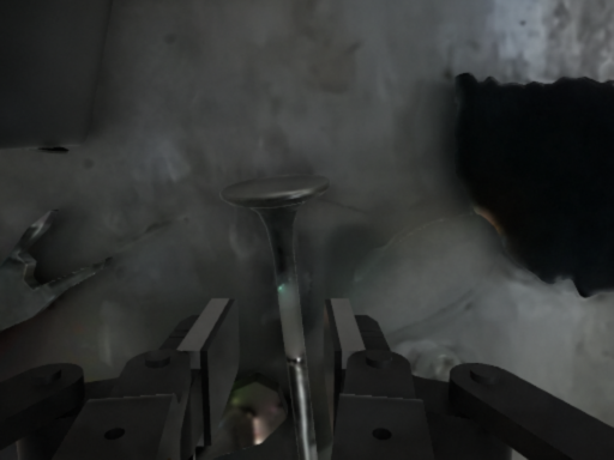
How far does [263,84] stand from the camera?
179 mm

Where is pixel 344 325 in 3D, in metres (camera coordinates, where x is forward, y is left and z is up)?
(0.110, -0.009, -0.023)

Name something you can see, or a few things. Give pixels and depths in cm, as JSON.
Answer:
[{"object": "red handled pliers", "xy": [20, 291], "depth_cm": 18.6}, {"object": "steel rod", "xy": [280, 210], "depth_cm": 15.8}]

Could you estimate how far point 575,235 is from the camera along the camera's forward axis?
0.174 m

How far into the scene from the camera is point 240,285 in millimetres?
193

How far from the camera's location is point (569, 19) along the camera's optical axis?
17.5 centimetres

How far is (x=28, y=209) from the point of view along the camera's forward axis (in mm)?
188

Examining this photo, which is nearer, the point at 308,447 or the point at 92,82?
the point at 92,82

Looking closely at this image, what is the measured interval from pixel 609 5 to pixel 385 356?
0.557ft

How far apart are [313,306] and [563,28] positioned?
0.145 meters

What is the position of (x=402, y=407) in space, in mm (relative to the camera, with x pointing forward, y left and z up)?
(65, -13, -25)

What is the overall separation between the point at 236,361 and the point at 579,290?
0.140m

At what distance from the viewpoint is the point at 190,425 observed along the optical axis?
0.090 m

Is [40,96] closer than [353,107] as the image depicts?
Yes

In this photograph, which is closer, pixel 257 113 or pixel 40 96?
pixel 40 96

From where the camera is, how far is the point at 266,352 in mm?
199

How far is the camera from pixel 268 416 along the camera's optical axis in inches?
7.56

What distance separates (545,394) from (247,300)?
133mm
